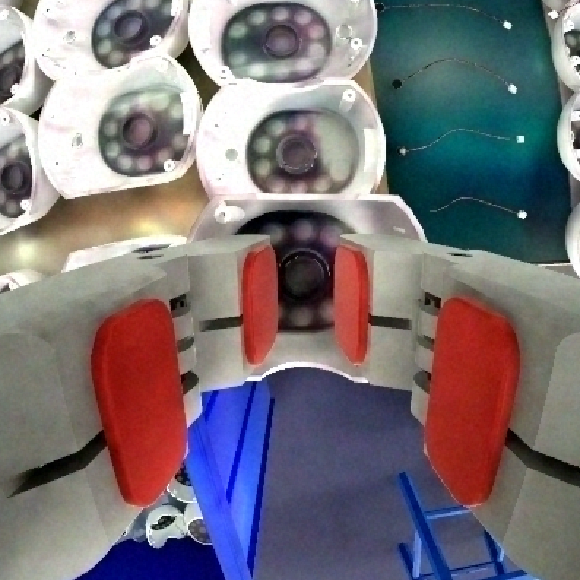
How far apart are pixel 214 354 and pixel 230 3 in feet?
0.604

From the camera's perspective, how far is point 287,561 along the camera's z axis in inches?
51.32

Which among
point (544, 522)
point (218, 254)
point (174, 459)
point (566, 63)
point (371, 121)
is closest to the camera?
point (544, 522)

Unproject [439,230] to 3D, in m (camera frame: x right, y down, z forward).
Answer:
(0.097, -0.041, 0.273)

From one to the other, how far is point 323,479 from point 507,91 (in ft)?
3.925

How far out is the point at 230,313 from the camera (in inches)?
4.09

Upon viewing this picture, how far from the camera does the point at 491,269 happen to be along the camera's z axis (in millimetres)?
70

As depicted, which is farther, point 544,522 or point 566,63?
point 566,63

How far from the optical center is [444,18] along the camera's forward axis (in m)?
0.240

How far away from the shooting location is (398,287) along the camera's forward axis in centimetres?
10.0

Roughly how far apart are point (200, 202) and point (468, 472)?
7.87 inches

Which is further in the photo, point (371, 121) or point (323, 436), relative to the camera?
point (323, 436)

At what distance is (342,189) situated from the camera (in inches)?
8.60

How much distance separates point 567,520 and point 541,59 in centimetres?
31.1

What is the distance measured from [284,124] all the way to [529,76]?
0.180 metres

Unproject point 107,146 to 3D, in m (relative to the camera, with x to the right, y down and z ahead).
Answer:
(-0.098, -0.081, 0.216)

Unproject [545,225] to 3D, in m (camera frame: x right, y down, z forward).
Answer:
(0.177, -0.051, 0.268)

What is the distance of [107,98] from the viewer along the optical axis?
8.15 inches

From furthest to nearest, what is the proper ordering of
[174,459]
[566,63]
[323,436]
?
[323,436], [566,63], [174,459]

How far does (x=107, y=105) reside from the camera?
8.30 inches

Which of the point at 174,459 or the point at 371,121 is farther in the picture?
the point at 371,121

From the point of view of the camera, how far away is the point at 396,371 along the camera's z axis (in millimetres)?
104

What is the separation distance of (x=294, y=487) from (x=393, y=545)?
1.447 ft
